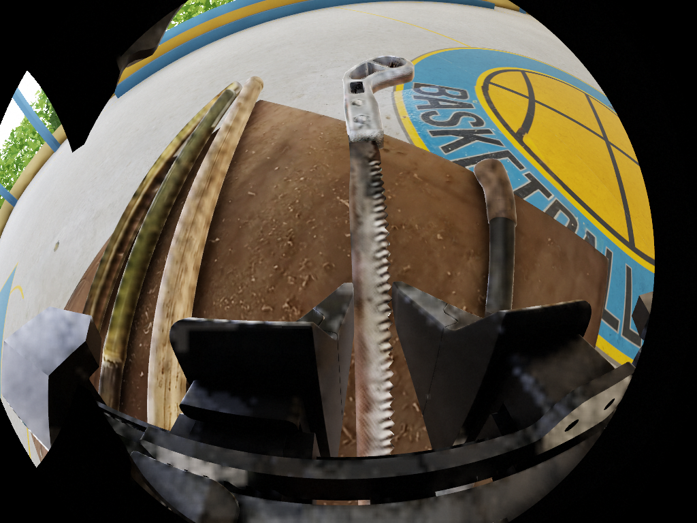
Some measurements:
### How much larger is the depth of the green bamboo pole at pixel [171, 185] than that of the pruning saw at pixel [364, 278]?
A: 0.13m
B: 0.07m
A: 0.13m

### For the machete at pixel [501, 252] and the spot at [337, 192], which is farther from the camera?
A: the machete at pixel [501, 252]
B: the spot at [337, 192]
B: the spot at [337, 192]

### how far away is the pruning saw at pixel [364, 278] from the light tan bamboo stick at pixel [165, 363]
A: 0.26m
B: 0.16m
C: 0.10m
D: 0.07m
B: 0.16m

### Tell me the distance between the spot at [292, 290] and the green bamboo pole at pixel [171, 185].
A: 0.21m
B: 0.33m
A: 0.21m

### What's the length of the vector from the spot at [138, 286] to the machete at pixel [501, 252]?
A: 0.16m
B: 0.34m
B: 0.34m

